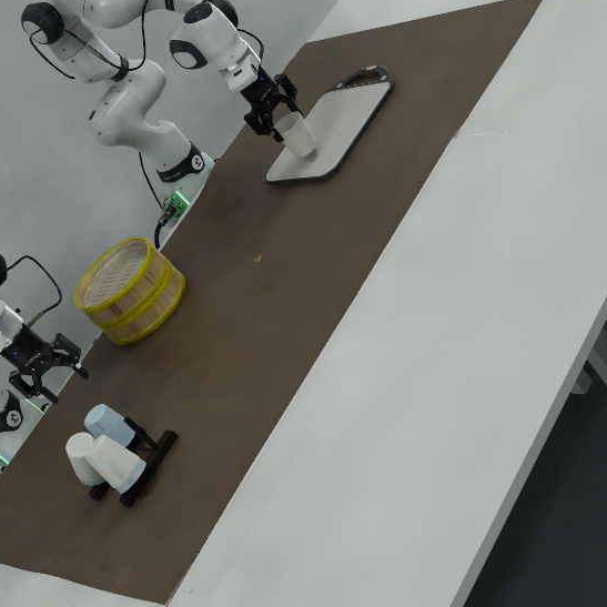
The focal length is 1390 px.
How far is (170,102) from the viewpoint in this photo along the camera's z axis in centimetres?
413.6

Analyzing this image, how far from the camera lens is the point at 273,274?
2952mm

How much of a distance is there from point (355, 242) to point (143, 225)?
1360 mm

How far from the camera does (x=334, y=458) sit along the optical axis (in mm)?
2389

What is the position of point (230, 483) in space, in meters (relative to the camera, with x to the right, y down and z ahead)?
(-0.133, 0.326, 2.521)

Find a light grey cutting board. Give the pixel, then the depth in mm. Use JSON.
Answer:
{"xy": [355, 110], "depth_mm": 3211}

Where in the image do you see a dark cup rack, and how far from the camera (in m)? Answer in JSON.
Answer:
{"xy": [133, 493], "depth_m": 2.666}

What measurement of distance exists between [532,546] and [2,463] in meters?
1.240

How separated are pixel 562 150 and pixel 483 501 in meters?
0.804

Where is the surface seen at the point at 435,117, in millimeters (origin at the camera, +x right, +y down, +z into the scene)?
(283, -400, 2994)

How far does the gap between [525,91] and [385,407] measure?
82.3cm

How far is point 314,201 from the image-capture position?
3.064m

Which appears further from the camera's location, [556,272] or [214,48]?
[214,48]

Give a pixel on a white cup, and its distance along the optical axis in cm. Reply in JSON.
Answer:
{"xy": [111, 454], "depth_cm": 262.0}

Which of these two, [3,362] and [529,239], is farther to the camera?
[3,362]

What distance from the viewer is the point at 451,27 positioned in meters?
3.253

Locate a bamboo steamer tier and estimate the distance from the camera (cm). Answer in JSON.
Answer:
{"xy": [145, 323], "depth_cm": 308.9}

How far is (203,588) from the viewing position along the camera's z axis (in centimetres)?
236.4

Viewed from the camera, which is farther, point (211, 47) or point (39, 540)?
point (211, 47)

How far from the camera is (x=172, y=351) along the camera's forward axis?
2.988 metres

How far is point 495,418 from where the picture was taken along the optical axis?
2.208 m
